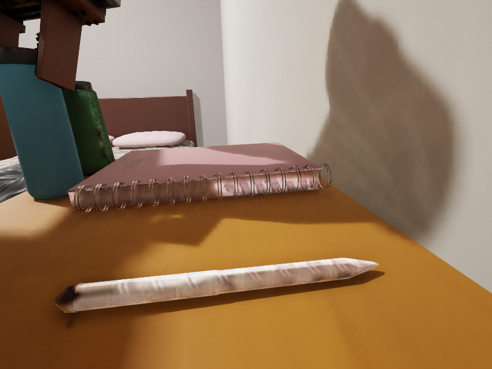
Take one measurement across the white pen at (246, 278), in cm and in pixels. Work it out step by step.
Physical size ≈ 12.7 cm
Endpoints: (73, 298), (378, 264)
Apparent size = sqrt((378 - 73)^2 + (298 - 264)^2) = 307 px
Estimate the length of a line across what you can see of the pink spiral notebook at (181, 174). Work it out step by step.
Physical size ≈ 20.3 cm
Endpoints: (76, 185), (311, 161)
Apparent size = sqrt((311 - 76)^2 + (185 - 161)^2) = 236 px
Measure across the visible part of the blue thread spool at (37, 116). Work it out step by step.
Physical size ≈ 12.2 cm
Endpoints: (19, 46), (58, 197)
Apparent size = sqrt((58 - 19)^2 + (197 - 46)^2) = 156 px
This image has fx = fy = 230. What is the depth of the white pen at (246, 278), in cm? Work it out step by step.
Distance = focal length * physical size / apparent size = 230 * 12.7 / 307 = 9.5 cm
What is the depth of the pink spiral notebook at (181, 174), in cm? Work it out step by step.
Distance = focal length * physical size / apparent size = 230 * 20.3 / 236 = 19.8 cm
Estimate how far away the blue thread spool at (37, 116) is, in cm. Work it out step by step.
Distance = focal length * physical size / apparent size = 230 * 12.2 / 156 = 18.0 cm
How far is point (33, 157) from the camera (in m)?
0.193
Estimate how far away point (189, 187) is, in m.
0.191
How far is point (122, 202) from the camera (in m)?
0.187
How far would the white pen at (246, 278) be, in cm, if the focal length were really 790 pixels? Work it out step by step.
Distance = focal length * physical size / apparent size = 790 * 12.7 / 307 = 32.7 cm
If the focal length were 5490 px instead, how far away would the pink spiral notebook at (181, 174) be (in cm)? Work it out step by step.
Distance = focal length * physical size / apparent size = 5490 * 20.3 / 236 = 472.2 cm
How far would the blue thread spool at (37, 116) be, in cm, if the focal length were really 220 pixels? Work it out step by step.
Distance = focal length * physical size / apparent size = 220 * 12.2 / 156 = 17.2 cm
